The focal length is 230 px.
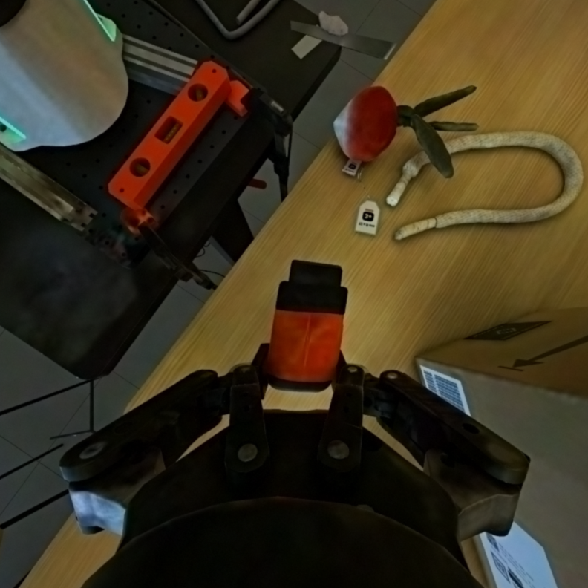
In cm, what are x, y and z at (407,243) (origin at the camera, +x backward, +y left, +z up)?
(-33.9, -17.3, 6.7)

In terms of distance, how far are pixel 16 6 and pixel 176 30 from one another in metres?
0.20

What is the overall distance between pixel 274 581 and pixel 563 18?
2.505 ft

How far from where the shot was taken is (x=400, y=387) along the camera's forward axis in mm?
93

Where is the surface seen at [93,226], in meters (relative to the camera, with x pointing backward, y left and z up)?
(-0.304, 0.245, 0.077)

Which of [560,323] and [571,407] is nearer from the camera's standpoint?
[571,407]

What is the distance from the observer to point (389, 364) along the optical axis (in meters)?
0.31

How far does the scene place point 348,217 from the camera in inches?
13.65

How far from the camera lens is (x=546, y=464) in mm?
143

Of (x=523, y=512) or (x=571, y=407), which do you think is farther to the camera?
(x=523, y=512)

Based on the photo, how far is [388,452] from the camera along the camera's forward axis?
64 mm

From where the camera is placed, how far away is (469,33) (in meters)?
0.40

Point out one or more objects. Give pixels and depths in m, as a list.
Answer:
- white rope (455, 145): 0.350 m
- measuring tape (305, 359): 0.118 m
- spirit level (154, 147): 0.291 m

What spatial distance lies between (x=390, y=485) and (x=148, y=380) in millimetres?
344

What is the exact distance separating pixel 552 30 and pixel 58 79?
705 millimetres

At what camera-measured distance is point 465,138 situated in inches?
13.76

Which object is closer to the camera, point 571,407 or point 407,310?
point 571,407

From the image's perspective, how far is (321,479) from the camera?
0.178ft
